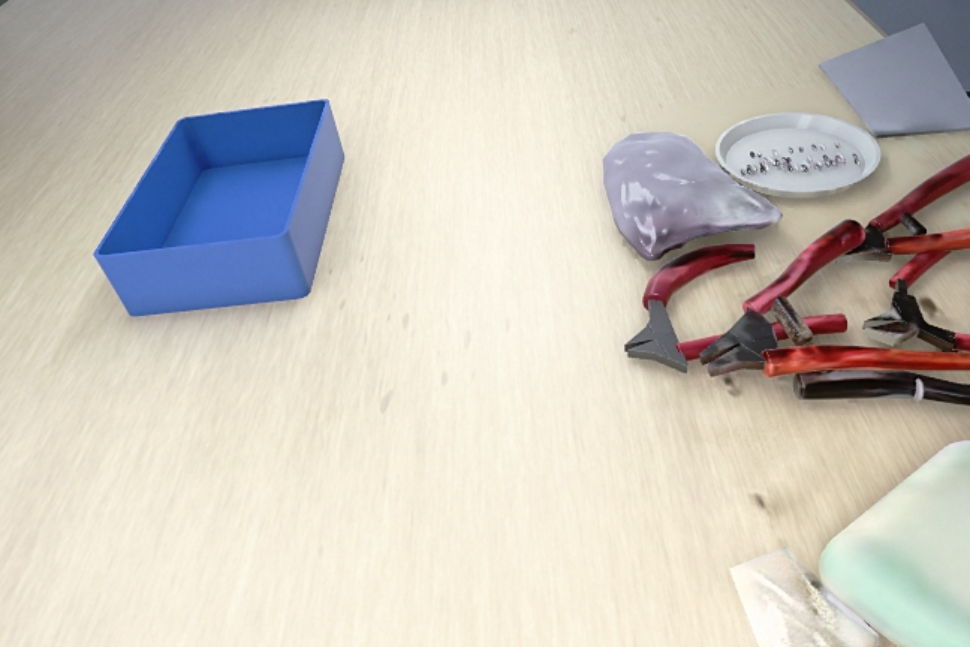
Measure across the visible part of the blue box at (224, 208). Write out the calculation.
True span: about 16.9 cm
Edges: (112, 223), (335, 195)
Span in pixels = sqrt((335 - 112)^2 + (223 - 195)^2) = 225 px
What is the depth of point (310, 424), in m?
0.448
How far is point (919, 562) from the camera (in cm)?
30.6
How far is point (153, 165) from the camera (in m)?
0.608
